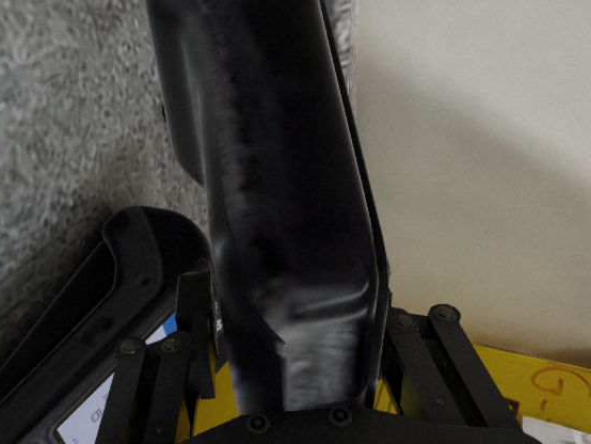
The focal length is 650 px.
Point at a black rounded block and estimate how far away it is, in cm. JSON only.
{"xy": [286, 218], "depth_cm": 12.2}
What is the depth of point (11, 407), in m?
0.232
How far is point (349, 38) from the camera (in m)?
0.363
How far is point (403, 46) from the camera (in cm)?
37.1
